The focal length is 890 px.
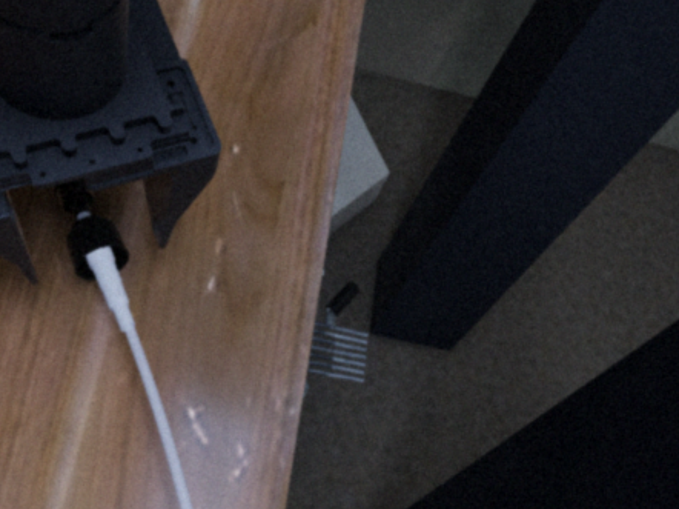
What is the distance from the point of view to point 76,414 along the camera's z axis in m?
0.441

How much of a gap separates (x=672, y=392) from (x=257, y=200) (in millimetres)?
286

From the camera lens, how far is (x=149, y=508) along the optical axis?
42.8 cm

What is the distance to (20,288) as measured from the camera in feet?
1.528

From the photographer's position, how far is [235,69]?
57.0cm

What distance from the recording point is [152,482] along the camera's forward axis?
1.427ft

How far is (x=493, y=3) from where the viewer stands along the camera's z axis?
1.589 metres

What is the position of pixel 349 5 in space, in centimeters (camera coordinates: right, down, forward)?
(0.6, -16.8, 61.9)

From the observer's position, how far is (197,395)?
1.516 ft

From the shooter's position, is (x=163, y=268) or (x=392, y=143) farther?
(x=392, y=143)

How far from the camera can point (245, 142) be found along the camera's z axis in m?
0.546

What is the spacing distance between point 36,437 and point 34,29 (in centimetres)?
21.6

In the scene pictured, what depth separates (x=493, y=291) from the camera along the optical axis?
132.0 centimetres

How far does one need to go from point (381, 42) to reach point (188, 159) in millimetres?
1368

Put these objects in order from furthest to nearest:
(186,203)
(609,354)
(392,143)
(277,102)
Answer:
(392,143), (609,354), (277,102), (186,203)

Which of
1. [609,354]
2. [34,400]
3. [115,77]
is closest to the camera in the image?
[115,77]

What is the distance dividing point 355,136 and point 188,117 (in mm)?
1193

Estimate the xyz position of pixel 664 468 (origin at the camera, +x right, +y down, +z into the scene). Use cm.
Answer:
(19.9, 13.2, 56.2)

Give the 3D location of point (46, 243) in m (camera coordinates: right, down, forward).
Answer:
(-0.162, -0.006, 0.482)

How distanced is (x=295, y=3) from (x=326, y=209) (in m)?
0.160

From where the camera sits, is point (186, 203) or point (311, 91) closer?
point (186, 203)

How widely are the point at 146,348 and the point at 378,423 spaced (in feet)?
3.252

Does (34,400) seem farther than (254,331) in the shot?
No
